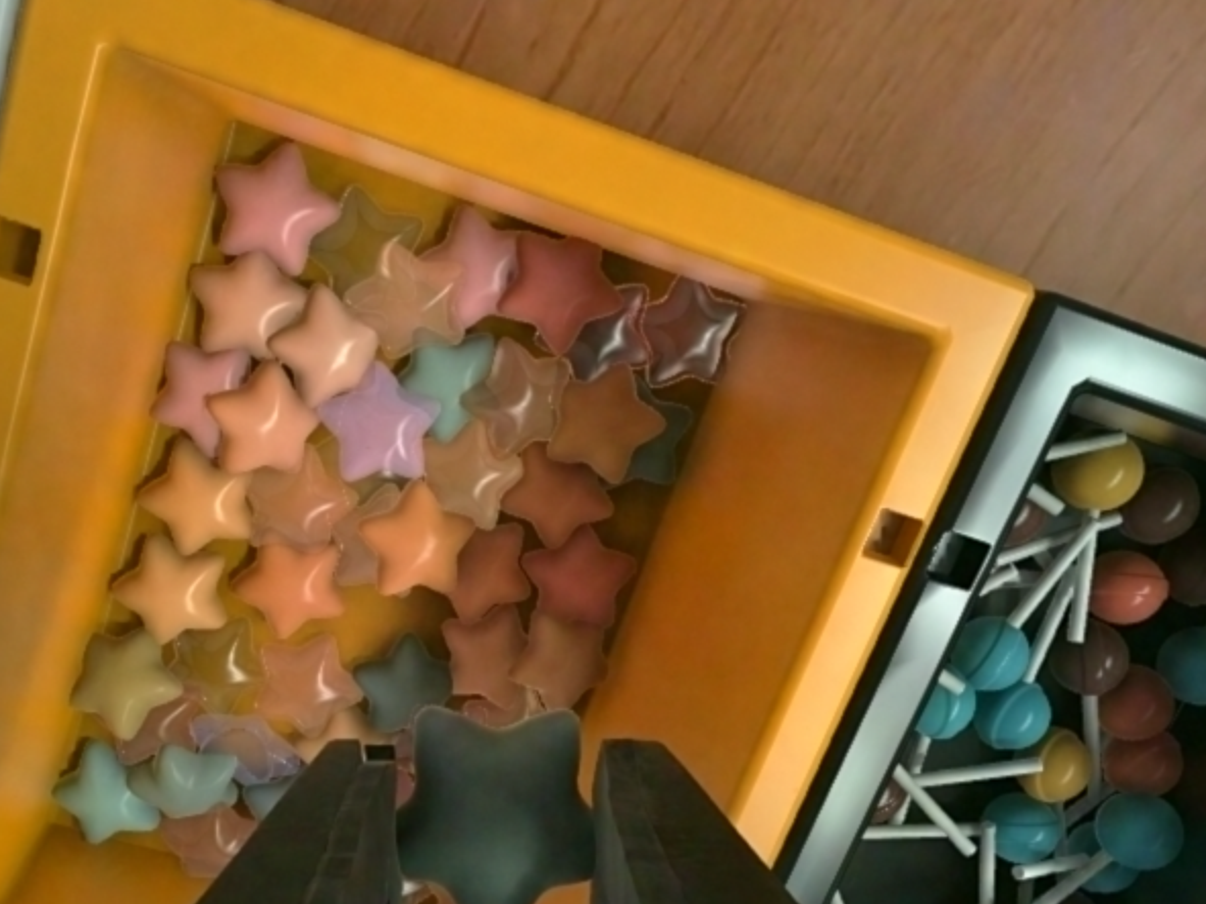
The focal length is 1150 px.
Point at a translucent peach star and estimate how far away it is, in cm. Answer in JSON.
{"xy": [396, 294], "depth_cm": 19.3}
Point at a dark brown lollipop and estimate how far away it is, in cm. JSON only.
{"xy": [1104, 660], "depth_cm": 21.9}
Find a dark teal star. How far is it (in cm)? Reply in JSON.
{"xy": [511, 841], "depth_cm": 9.6}
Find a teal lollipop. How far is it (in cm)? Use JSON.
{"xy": [1204, 656], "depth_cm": 22.3}
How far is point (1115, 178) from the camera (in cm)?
21.2
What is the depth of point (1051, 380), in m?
0.14
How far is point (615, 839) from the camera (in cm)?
7.9
